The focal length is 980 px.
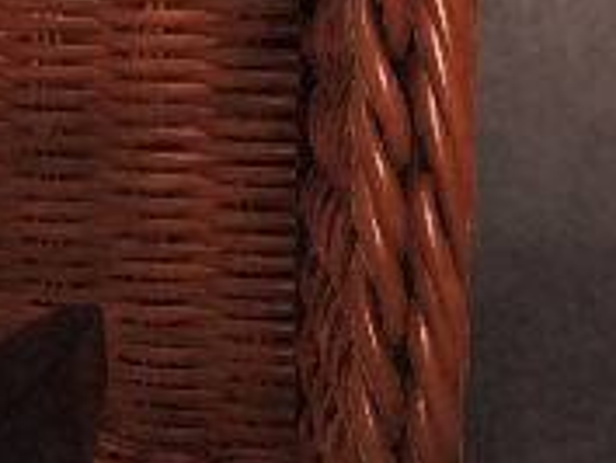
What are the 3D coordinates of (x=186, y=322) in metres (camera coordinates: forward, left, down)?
(0.197, 0.024, 0.018)

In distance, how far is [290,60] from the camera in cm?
17.8

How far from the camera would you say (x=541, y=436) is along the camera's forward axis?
0.190 metres

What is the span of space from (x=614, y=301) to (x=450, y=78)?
0.274ft

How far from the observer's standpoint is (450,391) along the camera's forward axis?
125mm

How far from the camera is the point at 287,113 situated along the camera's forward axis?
18.2 centimetres

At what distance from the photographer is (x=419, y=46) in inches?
4.49

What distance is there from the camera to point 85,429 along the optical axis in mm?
100

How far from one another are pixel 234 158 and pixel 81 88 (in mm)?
34

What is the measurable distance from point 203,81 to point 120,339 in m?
0.057

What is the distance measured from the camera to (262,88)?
0.588ft

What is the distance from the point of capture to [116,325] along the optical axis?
0.653 feet

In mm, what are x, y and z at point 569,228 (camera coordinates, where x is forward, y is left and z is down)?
(180, -48, -1)

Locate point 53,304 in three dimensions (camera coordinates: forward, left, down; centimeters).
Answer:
(20.4, 5.3, 1.5)

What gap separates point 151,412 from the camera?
0.202 metres

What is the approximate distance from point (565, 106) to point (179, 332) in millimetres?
86
